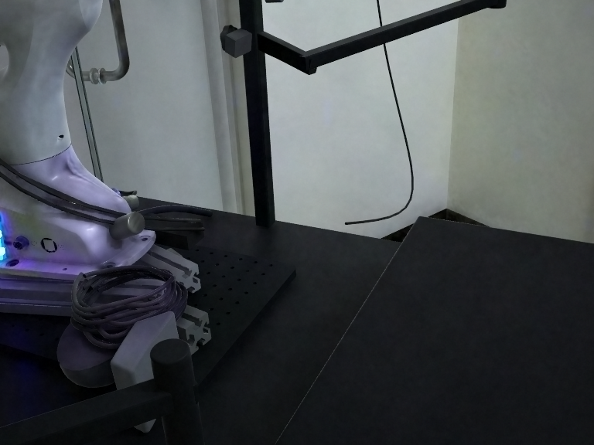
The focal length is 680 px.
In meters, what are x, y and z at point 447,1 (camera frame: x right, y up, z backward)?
(0.480, 0.705, -2.172)

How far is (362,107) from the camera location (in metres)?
2.10

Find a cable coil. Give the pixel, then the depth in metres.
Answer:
[87, 298], 0.835 metres

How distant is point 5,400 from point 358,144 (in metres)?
1.53

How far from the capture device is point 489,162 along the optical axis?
2.32 meters

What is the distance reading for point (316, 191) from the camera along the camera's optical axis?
210.6 cm

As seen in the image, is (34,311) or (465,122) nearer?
(34,311)

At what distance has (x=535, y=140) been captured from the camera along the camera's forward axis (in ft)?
7.04

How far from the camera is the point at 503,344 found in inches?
27.34

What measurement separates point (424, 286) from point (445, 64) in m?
1.63

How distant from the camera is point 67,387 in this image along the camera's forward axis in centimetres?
80.2

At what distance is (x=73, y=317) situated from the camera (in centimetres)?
80.2

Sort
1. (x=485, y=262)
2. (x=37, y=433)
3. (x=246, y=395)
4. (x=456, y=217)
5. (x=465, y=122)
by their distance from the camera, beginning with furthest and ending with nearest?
(x=456, y=217)
(x=465, y=122)
(x=485, y=262)
(x=246, y=395)
(x=37, y=433)

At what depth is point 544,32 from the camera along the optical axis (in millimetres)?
1999

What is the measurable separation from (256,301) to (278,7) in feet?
3.60

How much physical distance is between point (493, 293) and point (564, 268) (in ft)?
0.35

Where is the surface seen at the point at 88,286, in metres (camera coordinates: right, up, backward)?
(-0.254, -0.078, -0.829)

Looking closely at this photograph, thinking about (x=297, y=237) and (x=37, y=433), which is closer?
(x=37, y=433)
